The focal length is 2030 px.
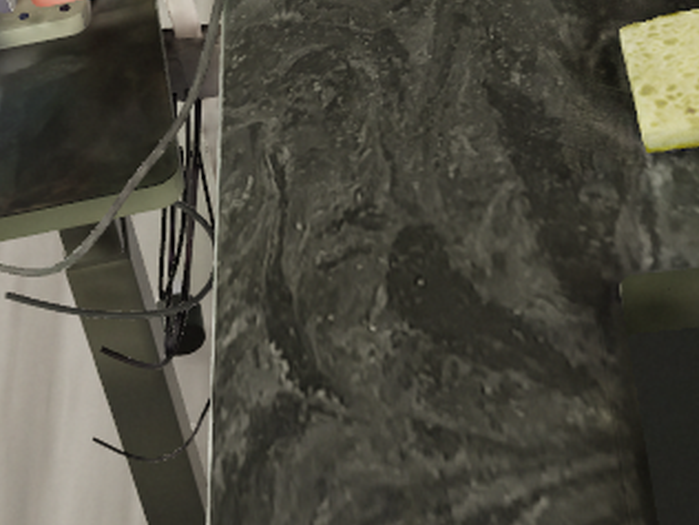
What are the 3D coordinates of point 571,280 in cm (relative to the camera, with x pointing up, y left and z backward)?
(-0.8, -9.8, -89.8)

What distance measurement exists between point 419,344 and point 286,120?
16.1cm

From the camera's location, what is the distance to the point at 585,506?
818mm

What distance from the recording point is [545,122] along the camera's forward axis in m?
0.966

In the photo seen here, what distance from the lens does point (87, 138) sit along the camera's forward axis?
1.163m

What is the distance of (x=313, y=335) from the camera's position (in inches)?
35.24

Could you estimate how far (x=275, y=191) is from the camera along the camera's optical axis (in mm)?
958

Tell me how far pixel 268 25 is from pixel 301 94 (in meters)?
0.057

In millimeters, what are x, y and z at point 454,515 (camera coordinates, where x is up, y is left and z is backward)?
(-101, -42, -823)

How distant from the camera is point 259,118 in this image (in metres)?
0.993

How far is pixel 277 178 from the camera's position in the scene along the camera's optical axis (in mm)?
964

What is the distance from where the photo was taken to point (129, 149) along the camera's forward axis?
1.152 m

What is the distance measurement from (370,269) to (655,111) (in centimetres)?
15.1

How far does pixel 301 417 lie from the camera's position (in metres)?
0.865

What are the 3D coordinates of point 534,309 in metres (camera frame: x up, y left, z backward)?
(-0.020, -0.080, -0.890)
